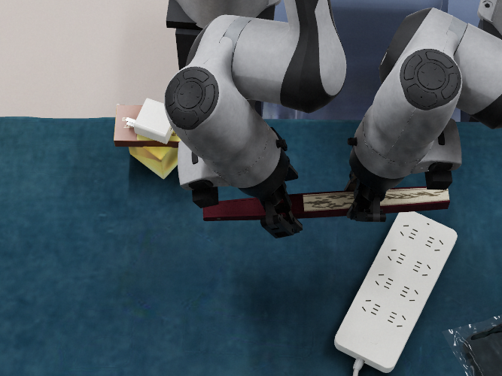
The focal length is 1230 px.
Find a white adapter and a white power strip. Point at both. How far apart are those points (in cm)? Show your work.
White adapter: at (151, 126), depth ≈ 175.3 cm
White power strip: at (406, 286), depth ≈ 172.9 cm
Offset in the image plane ≈ 42.7 cm
Depth offset = 175.3 − 172.9 = 2.4 cm
Total distance = √(offset in the image plane² + depth offset²) = √(42.7² + 2.4²) = 42.8 cm
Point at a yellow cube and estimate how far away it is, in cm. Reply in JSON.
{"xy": [156, 161], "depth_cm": 180.0}
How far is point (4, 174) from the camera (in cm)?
185.7
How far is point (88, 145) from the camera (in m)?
1.88
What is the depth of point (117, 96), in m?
2.68
